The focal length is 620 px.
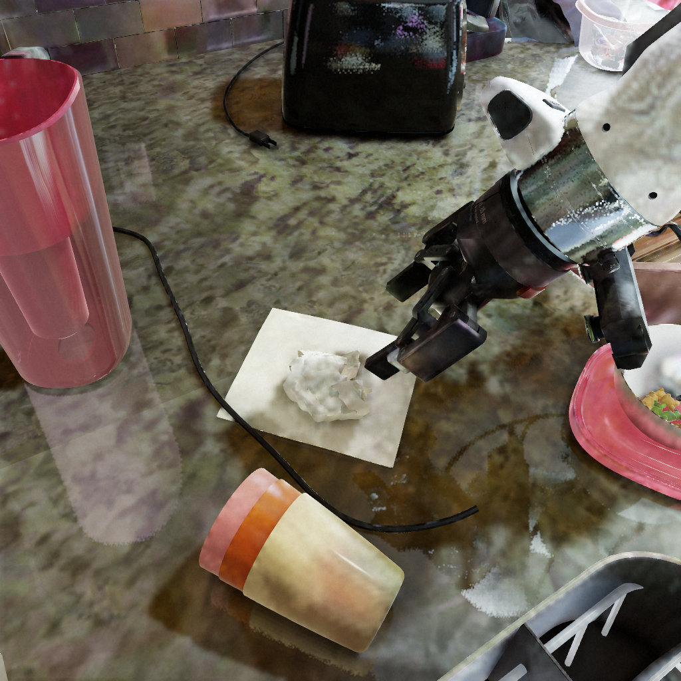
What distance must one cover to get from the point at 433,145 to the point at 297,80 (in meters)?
0.207

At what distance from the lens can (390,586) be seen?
0.383m

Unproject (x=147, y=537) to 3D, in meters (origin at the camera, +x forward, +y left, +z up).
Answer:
(0.458, 0.143, -0.145)

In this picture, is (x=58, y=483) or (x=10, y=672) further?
(x=58, y=483)

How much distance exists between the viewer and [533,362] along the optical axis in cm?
59.6

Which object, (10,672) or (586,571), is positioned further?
(10,672)

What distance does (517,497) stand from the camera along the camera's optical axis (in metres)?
0.494

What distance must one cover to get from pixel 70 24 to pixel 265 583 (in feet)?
2.950

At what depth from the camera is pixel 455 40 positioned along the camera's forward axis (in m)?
0.795

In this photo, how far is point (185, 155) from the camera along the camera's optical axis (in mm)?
828

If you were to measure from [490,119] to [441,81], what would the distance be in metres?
0.480

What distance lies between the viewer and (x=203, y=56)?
104.7cm

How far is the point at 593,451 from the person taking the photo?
1.697 ft

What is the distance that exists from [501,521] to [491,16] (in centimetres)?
96.5

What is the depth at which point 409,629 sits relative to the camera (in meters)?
0.421

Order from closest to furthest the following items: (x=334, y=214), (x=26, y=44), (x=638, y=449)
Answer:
1. (x=638, y=449)
2. (x=334, y=214)
3. (x=26, y=44)

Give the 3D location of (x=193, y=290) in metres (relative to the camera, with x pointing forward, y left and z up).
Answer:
(0.646, 0.153, 0.052)
